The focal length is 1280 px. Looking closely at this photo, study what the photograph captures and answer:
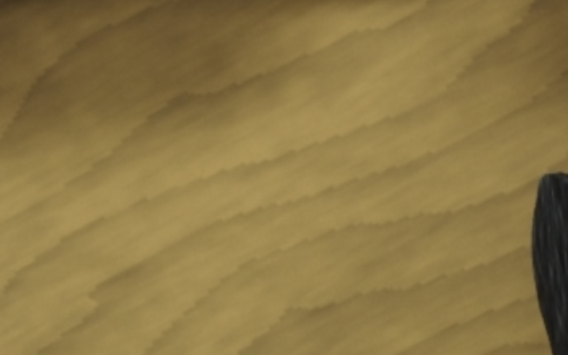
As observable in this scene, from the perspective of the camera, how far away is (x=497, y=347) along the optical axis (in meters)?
0.14

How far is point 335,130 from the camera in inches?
5.33

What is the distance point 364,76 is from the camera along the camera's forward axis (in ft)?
0.44

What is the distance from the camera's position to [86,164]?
0.14 m

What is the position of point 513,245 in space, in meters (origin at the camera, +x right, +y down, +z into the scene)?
(0.024, 0.007, 0.137)

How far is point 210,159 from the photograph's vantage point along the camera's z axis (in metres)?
0.14

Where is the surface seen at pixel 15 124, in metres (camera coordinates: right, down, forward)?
(-0.028, -0.006, 0.137)

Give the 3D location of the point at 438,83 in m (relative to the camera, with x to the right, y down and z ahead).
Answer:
(0.016, -0.010, 0.134)

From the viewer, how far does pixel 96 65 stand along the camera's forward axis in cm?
13.5

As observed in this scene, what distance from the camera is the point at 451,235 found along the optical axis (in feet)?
0.45

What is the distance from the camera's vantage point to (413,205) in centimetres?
13.7

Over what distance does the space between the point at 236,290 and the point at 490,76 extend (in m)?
0.04

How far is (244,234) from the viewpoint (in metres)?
0.14
